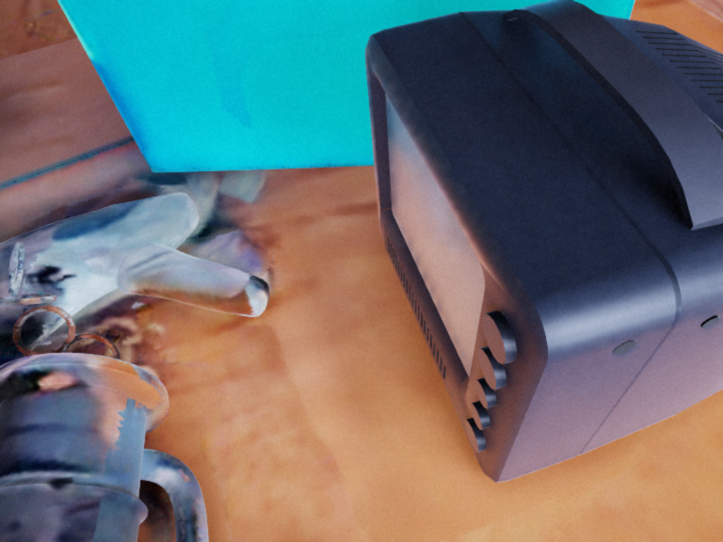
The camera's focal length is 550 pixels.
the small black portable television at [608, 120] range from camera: 8.3 inches
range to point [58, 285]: 12.4 inches
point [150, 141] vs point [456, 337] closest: point [456, 337]
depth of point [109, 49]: 14.0 inches
